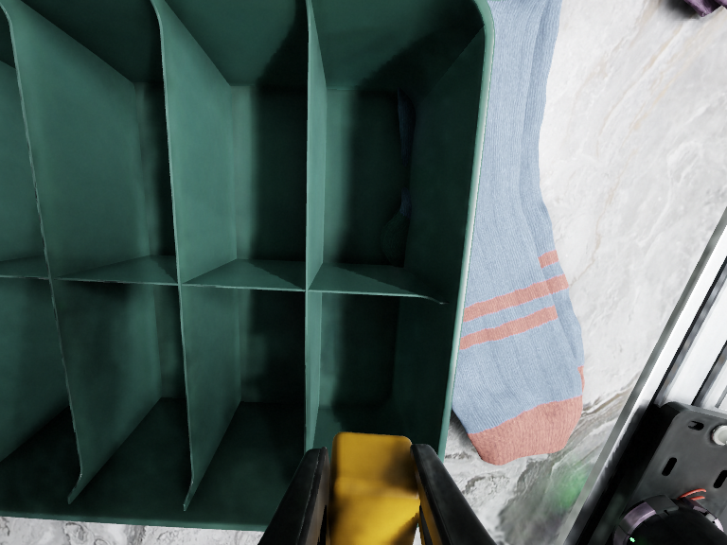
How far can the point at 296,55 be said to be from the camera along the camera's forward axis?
5.82 inches

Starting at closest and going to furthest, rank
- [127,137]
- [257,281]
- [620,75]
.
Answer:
[257,281]
[127,137]
[620,75]

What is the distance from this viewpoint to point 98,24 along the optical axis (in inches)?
4.95

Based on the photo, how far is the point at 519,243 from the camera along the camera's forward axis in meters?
0.206

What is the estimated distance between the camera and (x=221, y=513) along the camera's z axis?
0.486 ft

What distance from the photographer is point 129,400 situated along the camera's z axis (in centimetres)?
18.4

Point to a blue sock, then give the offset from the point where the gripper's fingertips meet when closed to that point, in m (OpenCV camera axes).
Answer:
(529, 195), offset (0.102, -0.107, 0.114)

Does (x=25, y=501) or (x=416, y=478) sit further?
(x=25, y=501)

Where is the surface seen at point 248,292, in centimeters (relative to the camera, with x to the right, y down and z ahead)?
(-8.0, 1.4, 20.6)

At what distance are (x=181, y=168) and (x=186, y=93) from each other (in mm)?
34

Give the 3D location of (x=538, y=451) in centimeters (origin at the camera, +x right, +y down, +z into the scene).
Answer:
(12.3, 12.9, 23.1)

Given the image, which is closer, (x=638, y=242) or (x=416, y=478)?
(x=416, y=478)

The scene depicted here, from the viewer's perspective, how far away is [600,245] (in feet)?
0.721

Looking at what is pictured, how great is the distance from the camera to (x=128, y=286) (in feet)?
0.586

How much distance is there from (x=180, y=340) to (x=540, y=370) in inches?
10.12

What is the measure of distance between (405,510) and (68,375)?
167 mm

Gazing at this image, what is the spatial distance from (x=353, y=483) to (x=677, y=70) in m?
0.286

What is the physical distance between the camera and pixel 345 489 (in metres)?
0.079
